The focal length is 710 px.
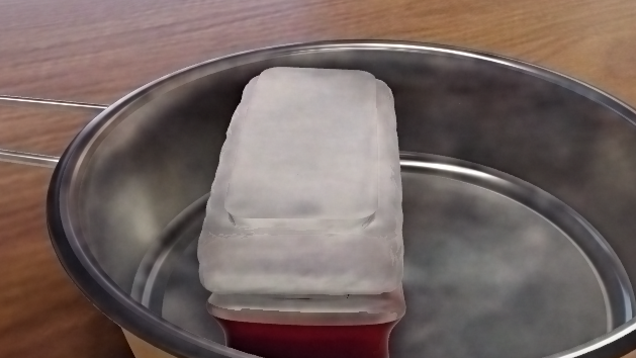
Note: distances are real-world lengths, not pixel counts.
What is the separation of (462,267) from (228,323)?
0.180 ft

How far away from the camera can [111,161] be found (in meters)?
0.13

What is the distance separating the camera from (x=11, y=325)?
0.422 feet

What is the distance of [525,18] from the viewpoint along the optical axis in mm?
263

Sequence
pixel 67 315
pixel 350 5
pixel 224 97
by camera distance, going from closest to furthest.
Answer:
1. pixel 67 315
2. pixel 224 97
3. pixel 350 5

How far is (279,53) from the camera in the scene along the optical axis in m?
0.16

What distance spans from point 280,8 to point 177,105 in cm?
13.5

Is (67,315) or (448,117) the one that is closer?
(67,315)

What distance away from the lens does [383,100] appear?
127 mm

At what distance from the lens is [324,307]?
97mm

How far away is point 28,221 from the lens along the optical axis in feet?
0.51

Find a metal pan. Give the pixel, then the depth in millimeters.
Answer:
(494, 277), 132 millimeters

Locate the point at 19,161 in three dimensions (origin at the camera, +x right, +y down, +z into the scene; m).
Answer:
(-0.046, -0.002, 0.120)

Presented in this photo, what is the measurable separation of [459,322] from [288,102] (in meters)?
0.05

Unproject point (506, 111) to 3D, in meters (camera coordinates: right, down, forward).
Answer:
(0.042, -0.015, 0.155)

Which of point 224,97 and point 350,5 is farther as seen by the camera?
point 350,5

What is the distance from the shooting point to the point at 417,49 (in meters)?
0.16

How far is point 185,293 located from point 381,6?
17.2cm
